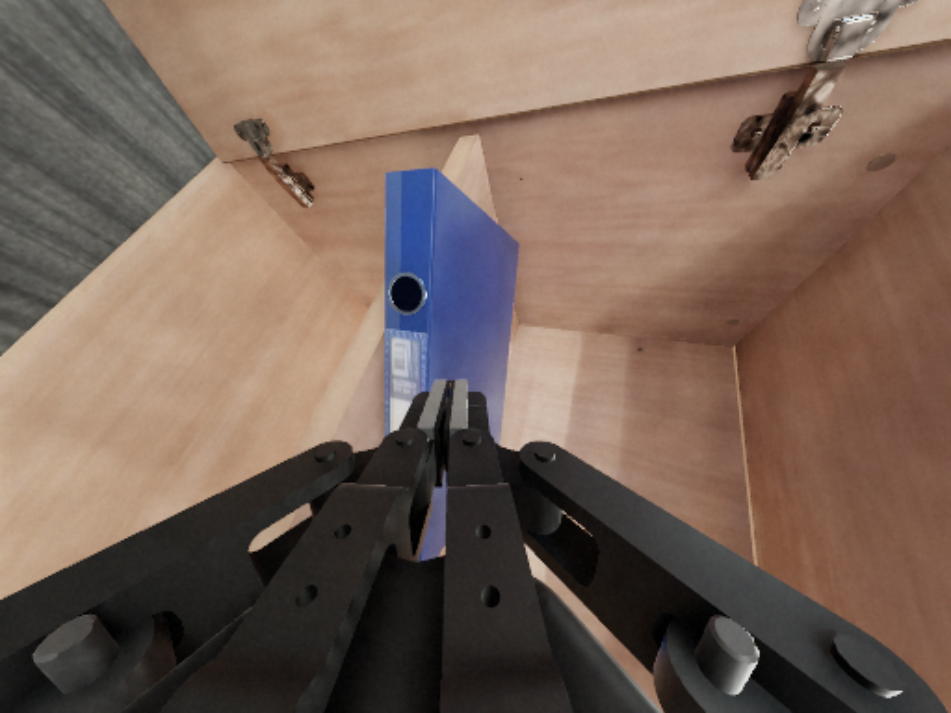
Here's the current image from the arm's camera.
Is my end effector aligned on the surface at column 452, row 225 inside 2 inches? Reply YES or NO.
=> NO
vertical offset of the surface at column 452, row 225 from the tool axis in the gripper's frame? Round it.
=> In the gripper's frame, the vertical correction needed to align with the surface at column 452, row 225 is 3 inches up.
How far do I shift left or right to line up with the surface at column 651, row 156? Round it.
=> The side-to-side move that centers the gripper on the surface at column 651, row 156 is 7 inches to the right.
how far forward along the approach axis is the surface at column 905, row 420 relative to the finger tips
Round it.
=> To be level with the surface at column 905, row 420, the gripper must still advance 4 inches.
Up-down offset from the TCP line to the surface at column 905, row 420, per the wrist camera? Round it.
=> On the wrist cam picture, the surface at column 905, row 420 is away from where the fingers aim, vertically, by 3 inches down.
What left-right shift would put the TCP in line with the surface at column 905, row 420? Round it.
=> In the left-right direction, the surface at column 905, row 420 is displaced from the claw by 14 inches to the right.
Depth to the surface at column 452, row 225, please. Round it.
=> The camera is separated from the surface at column 452, row 225 by 8 inches.
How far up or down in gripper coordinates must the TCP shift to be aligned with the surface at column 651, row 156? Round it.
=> For the arm to point straight at the surface at column 651, row 156, its up/down shift in the gripper's frame is 6 inches up.
